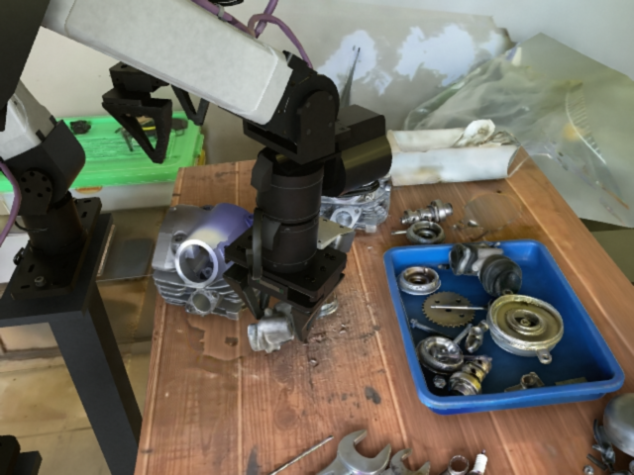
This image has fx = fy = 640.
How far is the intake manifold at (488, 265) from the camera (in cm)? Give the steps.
Actual size: about 8.5 cm
Opposite edges: (452, 247), (522, 282)
Size in the image = sqrt((522 - 452)^2 + (282 - 247)^2) = 78 px
Depth = focal length * actual size / size in the image = 640 * 8.5 / 78 = 69.7 cm
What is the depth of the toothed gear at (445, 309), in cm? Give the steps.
Actual size: about 5.1 cm
Opposite edges: (423, 309), (470, 309)
Size in the image = 470 - 423 = 47 px
Depth = focal length * actual size / size in the image = 640 * 5.1 / 47 = 69.4 cm
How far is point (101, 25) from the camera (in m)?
0.365
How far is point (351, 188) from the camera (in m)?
0.573
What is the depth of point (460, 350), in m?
0.635
